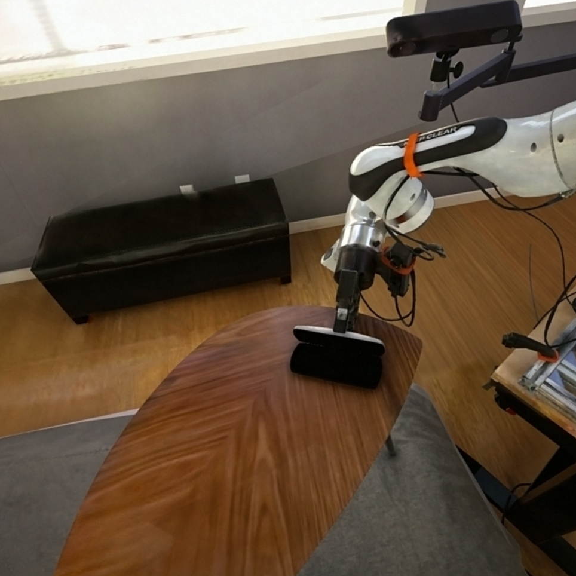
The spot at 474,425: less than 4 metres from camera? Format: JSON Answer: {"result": true}
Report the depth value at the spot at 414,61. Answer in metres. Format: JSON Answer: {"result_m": 1.85}
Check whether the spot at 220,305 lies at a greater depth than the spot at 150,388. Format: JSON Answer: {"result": true}
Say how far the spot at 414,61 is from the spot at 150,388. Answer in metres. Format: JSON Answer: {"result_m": 2.03}
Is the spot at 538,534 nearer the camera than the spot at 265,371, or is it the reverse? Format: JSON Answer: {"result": "spot at 265,371"}
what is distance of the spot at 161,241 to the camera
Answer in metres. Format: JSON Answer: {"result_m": 1.78}
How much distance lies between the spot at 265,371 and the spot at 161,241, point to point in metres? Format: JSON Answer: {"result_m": 1.29}
